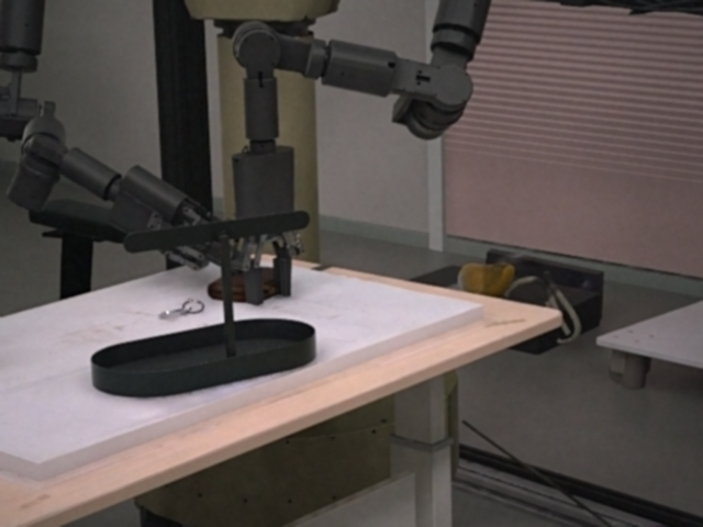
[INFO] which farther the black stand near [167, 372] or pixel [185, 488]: Pixel [185, 488].
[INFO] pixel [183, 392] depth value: 7 feet.
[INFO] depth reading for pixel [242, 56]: 8 feet.
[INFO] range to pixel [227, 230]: 7 feet.
